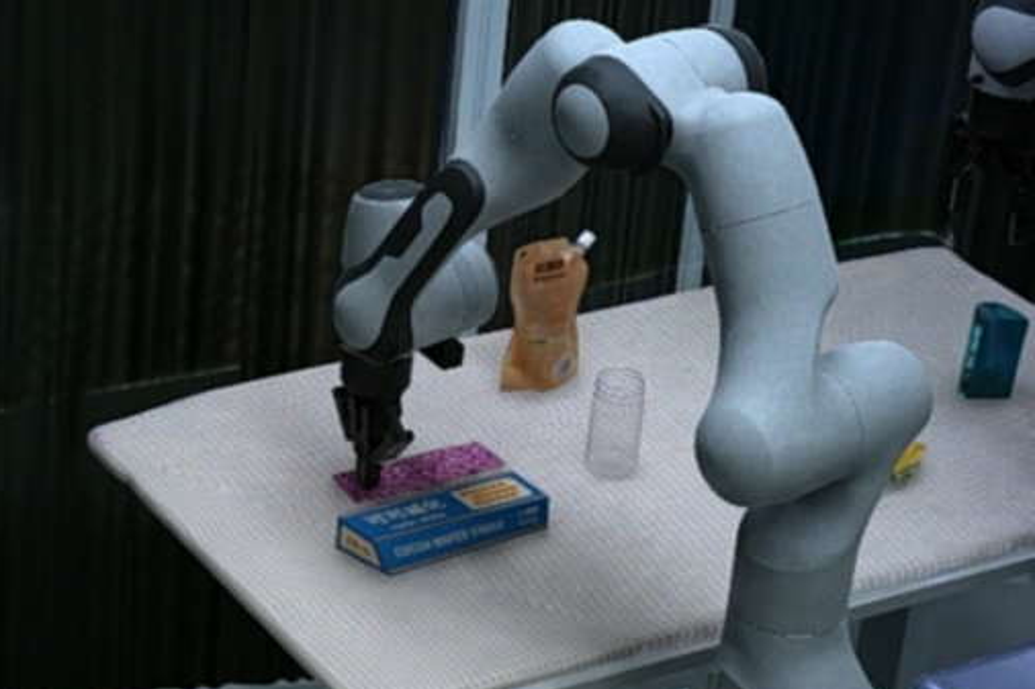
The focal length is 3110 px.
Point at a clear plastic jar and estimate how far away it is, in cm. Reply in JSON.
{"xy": [620, 444], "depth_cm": 334.9}
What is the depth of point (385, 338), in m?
3.031
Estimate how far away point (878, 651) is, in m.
3.808
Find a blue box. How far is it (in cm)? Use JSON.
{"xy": [457, 526], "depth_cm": 319.3}
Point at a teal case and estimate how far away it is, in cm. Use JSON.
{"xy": [988, 373], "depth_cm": 356.9}
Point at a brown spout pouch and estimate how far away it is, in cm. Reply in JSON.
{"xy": [547, 336], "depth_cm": 349.0}
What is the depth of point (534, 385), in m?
3.520
